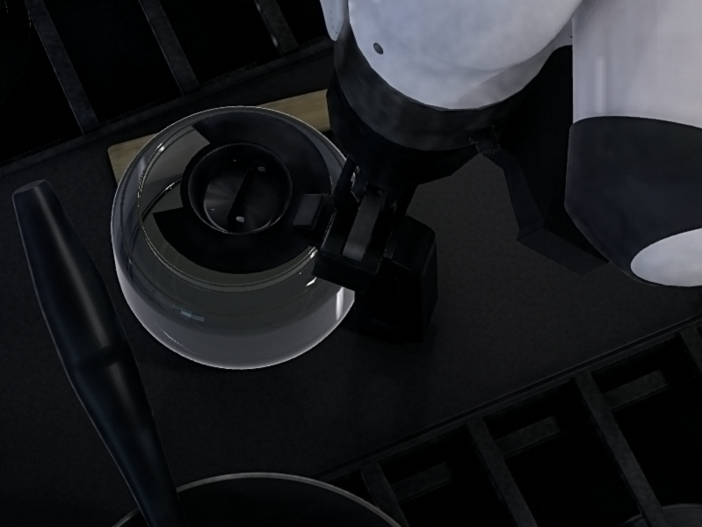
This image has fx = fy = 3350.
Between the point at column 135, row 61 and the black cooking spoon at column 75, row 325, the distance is 0.38 m.
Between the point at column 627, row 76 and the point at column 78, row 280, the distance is 0.30 m.
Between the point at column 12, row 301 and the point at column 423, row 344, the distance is 0.21 m.
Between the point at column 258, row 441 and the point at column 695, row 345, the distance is 0.23 m.
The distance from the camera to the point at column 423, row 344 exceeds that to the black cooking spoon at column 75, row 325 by 0.22 m.
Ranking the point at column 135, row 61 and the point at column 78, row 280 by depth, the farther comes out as the point at column 135, row 61.
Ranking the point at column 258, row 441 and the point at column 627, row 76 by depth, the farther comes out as the point at column 258, row 441.
